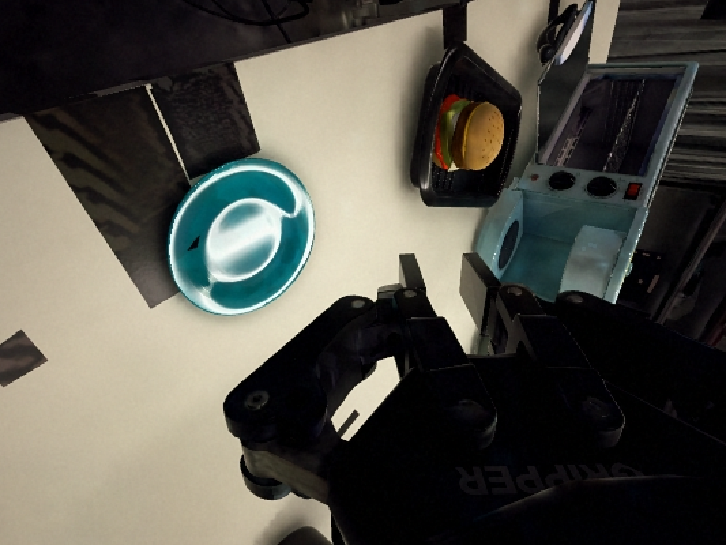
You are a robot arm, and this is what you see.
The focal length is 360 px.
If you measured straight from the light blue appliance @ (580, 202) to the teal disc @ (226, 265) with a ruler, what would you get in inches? The actual distance between the light blue appliance @ (580, 202) and the teal disc @ (226, 265) is close to 20.0 inches.
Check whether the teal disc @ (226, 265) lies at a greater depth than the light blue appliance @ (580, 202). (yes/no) No
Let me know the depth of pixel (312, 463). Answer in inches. The distance between the lens and pixel (312, 463) is 3.0 inches.
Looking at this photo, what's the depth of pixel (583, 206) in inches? Along the camera's viewing axis, pixel (583, 206) is 20.7 inches out.
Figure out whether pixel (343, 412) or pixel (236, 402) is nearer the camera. Of pixel (236, 402) and pixel (343, 412), the camera is closer to pixel (236, 402).
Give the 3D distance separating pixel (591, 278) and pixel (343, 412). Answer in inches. The vector from pixel (591, 278) to pixel (343, 412) has a length of 14.5 inches.
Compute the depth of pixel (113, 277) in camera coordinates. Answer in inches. Pixel (113, 277) has a depth from the camera of 7.6 inches.
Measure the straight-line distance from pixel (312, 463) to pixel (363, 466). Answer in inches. A string stretched from pixel (312, 463) to pixel (363, 466) would measure 0.5 inches.
